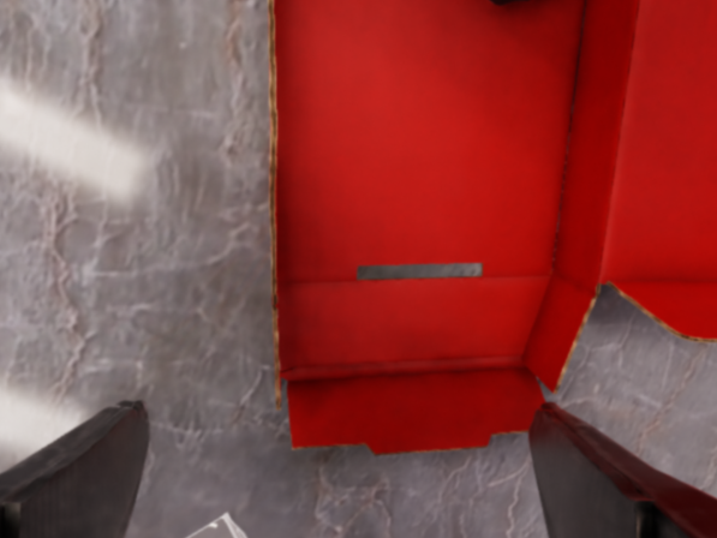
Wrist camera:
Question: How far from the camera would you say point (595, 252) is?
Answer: It's 16.1 cm away.

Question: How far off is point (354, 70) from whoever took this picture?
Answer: It's 15.8 cm away.

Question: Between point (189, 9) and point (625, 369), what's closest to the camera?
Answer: Point (189, 9) is in front.

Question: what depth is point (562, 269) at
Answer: Maybe 17.7 cm.

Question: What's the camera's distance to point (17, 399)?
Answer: I'd estimate 17.0 cm.

